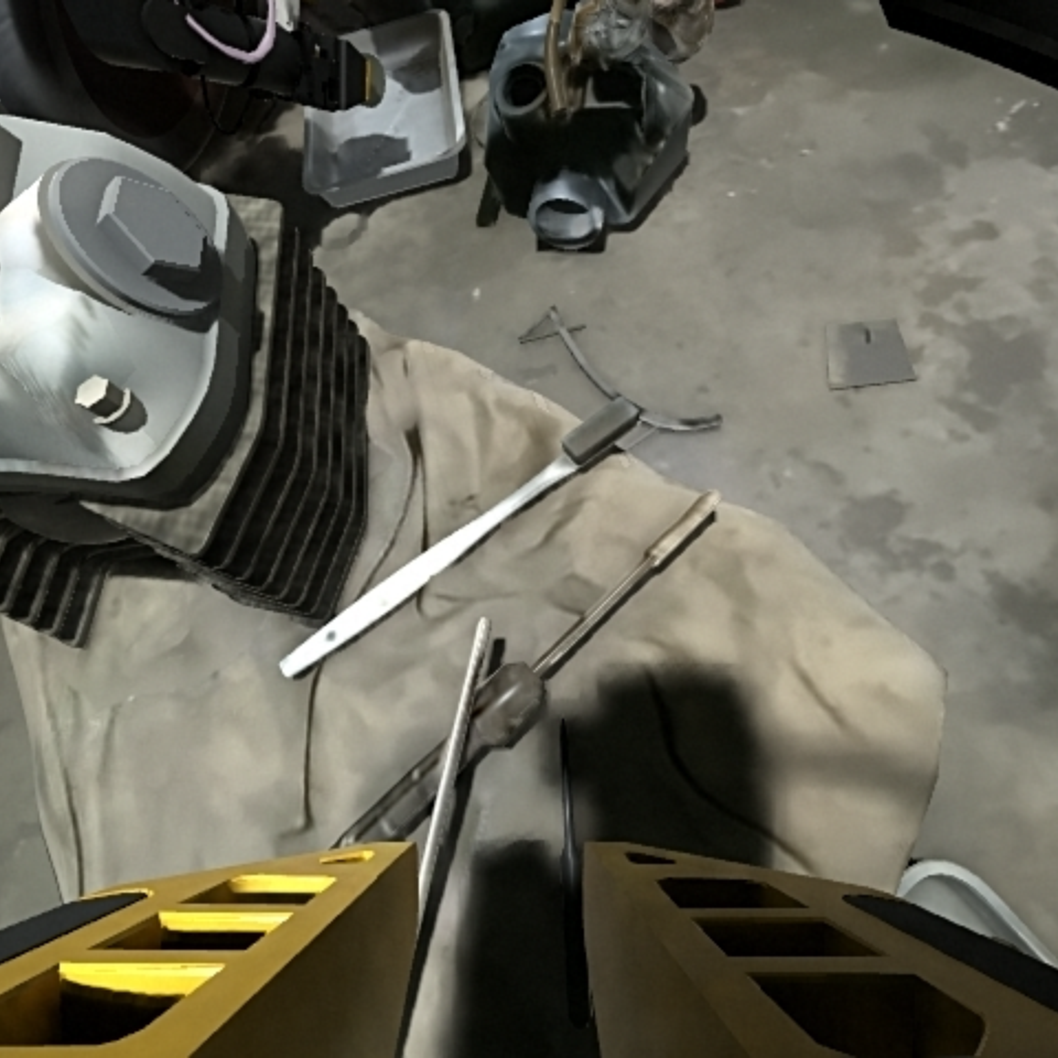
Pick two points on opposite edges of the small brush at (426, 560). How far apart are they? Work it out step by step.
Real size ~ 15.9 cm
Edges: (282, 668), (634, 406)
Apparent size = sqrt((634 - 282)**2 + (668 - 406)**2) = 439 px
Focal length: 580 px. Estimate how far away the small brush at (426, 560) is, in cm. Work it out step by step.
Distance from the camera = focal length * real size / apparent size = 580 * 15.9 / 439 = 21.0 cm
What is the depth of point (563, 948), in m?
0.17
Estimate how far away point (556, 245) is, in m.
0.69
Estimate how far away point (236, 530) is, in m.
0.17
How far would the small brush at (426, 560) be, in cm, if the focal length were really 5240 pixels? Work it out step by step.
Distance from the camera = focal length * real size / apparent size = 5240 * 15.9 / 439 = 189.8 cm
